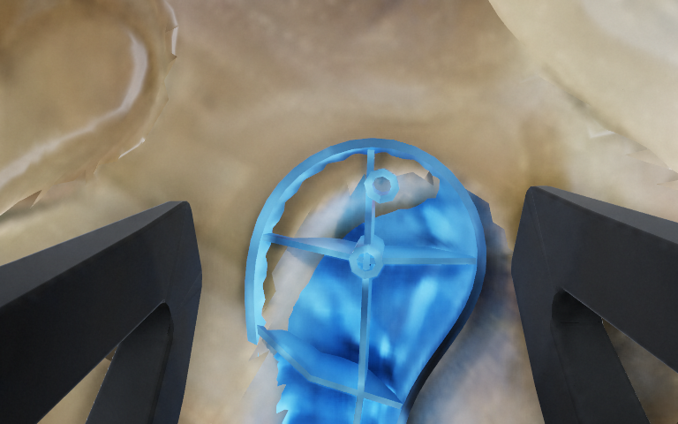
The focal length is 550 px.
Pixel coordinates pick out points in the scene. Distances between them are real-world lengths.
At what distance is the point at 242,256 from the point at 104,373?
0.087 ft

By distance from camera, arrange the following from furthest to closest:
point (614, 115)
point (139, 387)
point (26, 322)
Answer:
point (614, 115)
point (139, 387)
point (26, 322)

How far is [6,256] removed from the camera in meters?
0.082

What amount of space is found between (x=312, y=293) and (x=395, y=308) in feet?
0.050

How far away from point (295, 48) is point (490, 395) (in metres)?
0.063

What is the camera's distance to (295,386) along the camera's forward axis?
0.097 metres

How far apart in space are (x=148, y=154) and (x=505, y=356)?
0.219ft

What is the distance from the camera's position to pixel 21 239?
0.278 ft

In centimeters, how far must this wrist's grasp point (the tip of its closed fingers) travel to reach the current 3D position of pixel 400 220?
2.3

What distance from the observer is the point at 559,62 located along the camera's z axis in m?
0.086

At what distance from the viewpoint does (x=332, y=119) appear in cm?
8.9

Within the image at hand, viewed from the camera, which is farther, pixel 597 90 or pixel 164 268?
pixel 597 90

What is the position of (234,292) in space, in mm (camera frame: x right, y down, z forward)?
(-17, 13, 91)

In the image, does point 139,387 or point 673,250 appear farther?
point 139,387

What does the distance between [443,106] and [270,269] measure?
0.126 feet

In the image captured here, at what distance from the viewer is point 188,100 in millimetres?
90

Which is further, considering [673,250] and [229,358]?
[229,358]

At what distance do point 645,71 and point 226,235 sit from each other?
74 mm

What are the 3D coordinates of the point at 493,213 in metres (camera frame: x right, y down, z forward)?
(0.025, 0.000, 0.089)

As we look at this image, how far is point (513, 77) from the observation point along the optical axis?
84 mm

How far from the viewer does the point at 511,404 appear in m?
0.083

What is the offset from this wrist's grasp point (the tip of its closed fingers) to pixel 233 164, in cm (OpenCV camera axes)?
(-1.9, -1.1, 1.3)

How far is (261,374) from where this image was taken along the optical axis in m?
0.088

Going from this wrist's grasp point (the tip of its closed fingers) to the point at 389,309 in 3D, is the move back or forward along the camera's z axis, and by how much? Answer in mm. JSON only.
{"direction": "forward", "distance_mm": 22}

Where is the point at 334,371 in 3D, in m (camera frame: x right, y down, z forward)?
(-0.001, 0.027, 0.094)

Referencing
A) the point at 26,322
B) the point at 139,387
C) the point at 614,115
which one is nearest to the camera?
the point at 26,322

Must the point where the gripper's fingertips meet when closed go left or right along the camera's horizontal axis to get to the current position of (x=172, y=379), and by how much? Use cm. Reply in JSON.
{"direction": "left", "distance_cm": 2.3}
